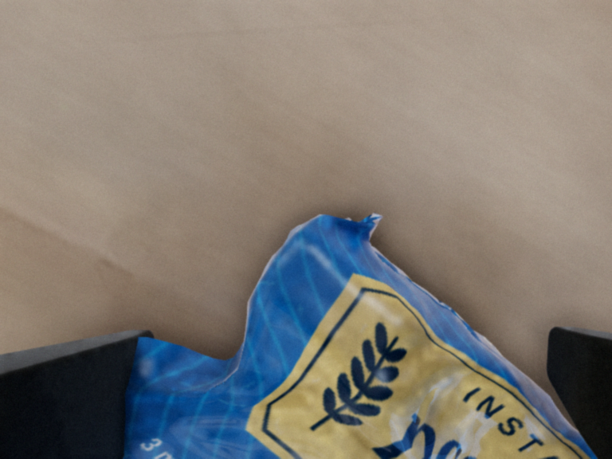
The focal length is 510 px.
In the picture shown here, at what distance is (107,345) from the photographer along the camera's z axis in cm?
8.2

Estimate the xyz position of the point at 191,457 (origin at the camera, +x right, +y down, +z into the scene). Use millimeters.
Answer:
(-19, 38, 86)

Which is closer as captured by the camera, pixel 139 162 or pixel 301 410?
pixel 301 410

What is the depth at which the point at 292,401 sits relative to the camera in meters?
0.083

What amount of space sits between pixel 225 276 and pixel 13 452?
0.064 metres

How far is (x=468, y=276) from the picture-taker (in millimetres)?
120

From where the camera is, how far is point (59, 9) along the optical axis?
0.370ft

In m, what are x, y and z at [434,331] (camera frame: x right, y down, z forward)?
(0.023, 0.018, 0.092)

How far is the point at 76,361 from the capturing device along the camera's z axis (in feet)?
0.237

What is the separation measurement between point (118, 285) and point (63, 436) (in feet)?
0.175

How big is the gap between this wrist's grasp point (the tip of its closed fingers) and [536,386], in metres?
0.042

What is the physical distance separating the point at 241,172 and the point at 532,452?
0.084 metres

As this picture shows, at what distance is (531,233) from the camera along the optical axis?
0.119 meters

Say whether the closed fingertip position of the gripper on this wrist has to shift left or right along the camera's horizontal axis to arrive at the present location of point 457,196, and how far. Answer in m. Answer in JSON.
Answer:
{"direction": "right", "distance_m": 0.026}

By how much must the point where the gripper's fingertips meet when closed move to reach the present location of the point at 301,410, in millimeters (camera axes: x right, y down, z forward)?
(-9, 2, -22)

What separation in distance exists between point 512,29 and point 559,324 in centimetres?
7.0

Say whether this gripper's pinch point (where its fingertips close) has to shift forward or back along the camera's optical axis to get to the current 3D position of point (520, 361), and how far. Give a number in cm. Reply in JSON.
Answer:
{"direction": "forward", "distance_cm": 1.8}

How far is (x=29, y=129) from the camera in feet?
0.379

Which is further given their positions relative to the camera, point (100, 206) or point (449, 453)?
point (100, 206)

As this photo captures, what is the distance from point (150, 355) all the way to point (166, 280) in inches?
1.19

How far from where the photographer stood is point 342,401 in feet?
0.266

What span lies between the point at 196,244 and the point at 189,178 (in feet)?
0.051

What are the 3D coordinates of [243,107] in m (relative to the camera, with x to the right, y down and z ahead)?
(-0.014, -0.028, 0.115)

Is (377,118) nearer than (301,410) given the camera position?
No

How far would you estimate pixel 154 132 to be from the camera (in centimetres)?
11.6
